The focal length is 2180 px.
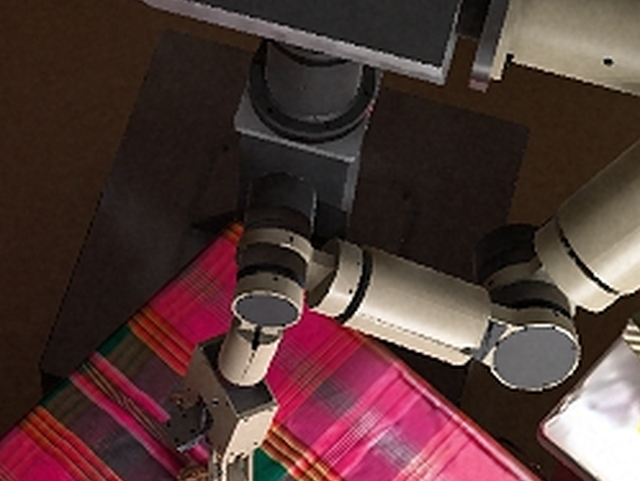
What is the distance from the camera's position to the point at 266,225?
178.4 centimetres

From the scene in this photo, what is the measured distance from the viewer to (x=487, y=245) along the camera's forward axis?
194.5 cm

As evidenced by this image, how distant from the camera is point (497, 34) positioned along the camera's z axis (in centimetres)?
177.9

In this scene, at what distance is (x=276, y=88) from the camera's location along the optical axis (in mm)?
2267

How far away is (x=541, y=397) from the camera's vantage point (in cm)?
295.8

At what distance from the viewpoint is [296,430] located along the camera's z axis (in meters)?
2.108

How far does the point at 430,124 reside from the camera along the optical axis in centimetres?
279.0

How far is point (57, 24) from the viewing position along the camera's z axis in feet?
10.391

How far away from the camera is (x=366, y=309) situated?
1795 millimetres
